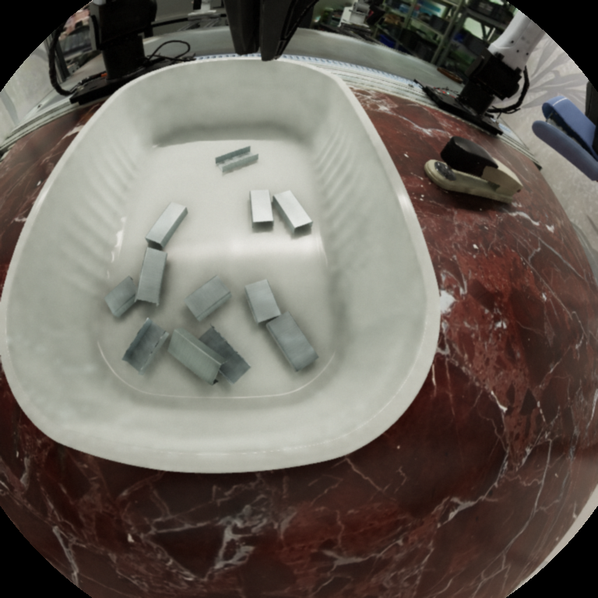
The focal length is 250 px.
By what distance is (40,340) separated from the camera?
6.4cm

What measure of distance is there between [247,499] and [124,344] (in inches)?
4.01

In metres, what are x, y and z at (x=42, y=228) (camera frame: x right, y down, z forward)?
(-0.113, -0.031, 0.066)

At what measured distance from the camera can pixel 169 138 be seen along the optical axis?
166mm

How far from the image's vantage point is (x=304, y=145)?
18.1cm

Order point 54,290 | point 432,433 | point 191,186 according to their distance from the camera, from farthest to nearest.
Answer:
1. point 191,186
2. point 432,433
3. point 54,290

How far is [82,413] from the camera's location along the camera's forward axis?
0.203ft

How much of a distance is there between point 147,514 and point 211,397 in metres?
0.083

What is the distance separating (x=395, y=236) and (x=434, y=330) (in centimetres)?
4.0

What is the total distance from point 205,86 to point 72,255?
0.549 ft

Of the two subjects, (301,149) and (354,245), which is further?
(301,149)

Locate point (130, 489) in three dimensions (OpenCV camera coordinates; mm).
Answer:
(-90, 101, 84)

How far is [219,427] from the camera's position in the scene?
82 mm

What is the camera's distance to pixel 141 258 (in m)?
0.127

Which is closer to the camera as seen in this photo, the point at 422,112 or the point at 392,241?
the point at 392,241

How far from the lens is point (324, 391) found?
0.358 feet

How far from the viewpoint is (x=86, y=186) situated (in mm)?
96
